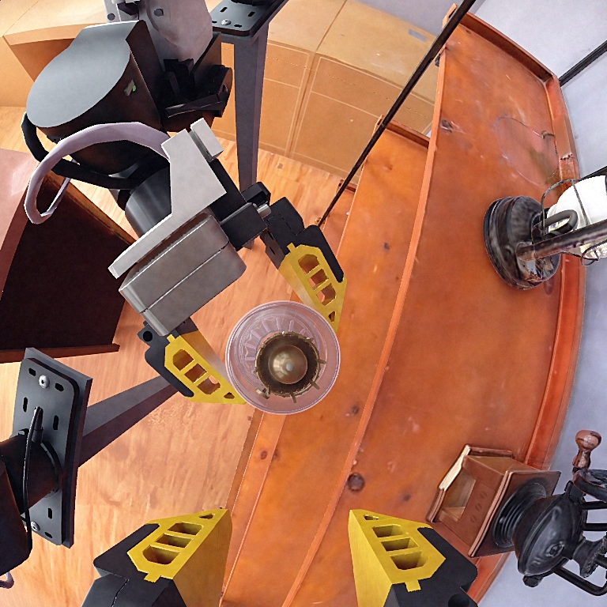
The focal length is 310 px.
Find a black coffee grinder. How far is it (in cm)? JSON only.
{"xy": [542, 524], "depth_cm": 14.2}
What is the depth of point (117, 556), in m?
0.059
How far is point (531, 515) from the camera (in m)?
0.162
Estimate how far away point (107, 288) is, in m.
1.158
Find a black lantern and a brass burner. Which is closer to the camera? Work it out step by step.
Black lantern: pixel (537, 234), depth: about 23.3 cm
Brass burner: pixel (292, 372), depth: about 13.9 cm
Compare the depths: 13.9 < 23.3
Closer to the camera: brass burner
